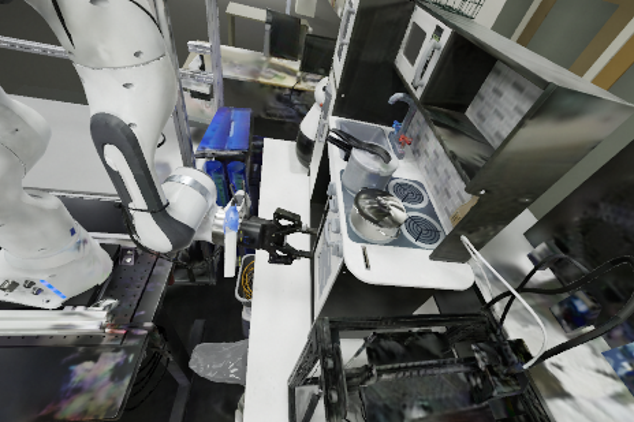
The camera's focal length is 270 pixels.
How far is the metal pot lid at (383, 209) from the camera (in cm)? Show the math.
Real span ≈ 11.8 cm
Endpoints: (355, 195), (404, 220)
Span in the image = √((404 - 355)² + (220 - 195)²) = 55 px
Distance from the camera = focal length × real span / span in the image = 270 × 11.8 / 55 = 57.9 cm
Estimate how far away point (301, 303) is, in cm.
99.9
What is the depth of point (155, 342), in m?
0.686
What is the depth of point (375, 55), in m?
0.819
